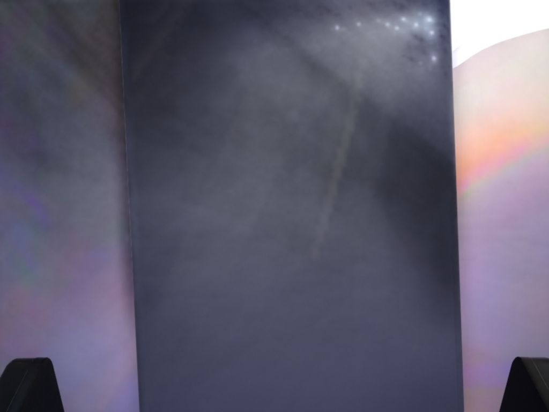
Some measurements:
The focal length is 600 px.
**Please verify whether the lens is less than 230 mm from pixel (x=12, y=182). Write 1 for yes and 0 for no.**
1

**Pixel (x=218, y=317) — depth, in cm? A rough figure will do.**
It's roughly 14 cm from the lens.

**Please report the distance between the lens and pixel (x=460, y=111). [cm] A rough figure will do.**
Approximately 17 cm.

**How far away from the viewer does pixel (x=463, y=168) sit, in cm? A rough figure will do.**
Approximately 16 cm.

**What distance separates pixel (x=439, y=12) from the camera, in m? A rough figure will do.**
Estimated at 0.14 m.

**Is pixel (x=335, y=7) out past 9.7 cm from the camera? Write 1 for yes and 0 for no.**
1

